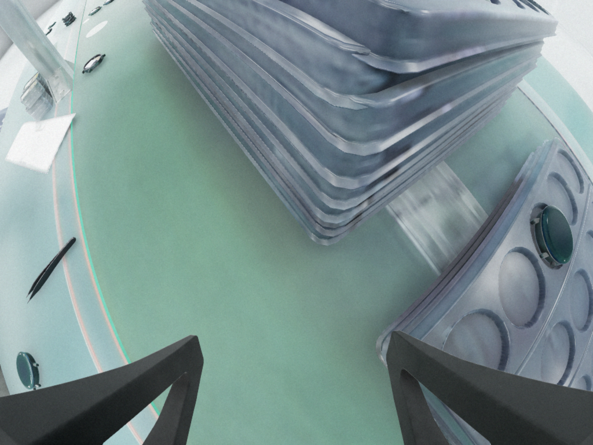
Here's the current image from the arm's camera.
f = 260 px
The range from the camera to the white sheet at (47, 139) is 242 millimetres.
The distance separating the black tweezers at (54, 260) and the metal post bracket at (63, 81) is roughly 332 millimetres.
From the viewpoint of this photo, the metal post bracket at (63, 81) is 266 millimetres away.
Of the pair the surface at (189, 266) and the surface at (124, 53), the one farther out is the surface at (124, 53).
